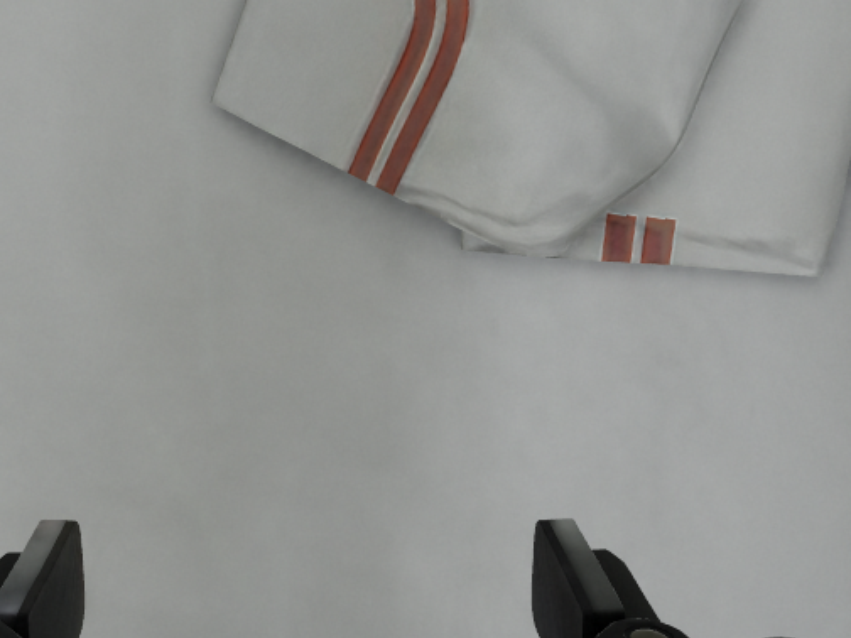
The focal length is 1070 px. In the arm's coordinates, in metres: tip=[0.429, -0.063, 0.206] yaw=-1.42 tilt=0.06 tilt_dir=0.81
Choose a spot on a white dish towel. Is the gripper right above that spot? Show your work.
White dish towel: pixel (563, 36)
Where the gripper would land: (331, 298)
Error right in the picture: about 0.089 m
Error up in the picture: about 0.110 m
Picture right, in the arm's axes = (cos(yaw), sin(yaw)) = (cos(-1.42), sin(-1.42)) = (0.150, -0.989)
Picture up, in the arm's axes = (-sin(yaw), cos(yaw)) = (0.989, 0.150)
Move = error right * picture right + error up * picture up = 0.089 * (0.150, -0.989) + 0.110 * (0.989, 0.150) = (0.122, -0.072) m
New position = tip + move = (0.429, -0.063) + (0.122, -0.072) = (0.551, -0.135) m
Length of the move = sqrt(0.122^2 + (-0.072)^2) = 0.142 m
Lined up (within 0.02 m)? 0.142 >= 0.02, so no
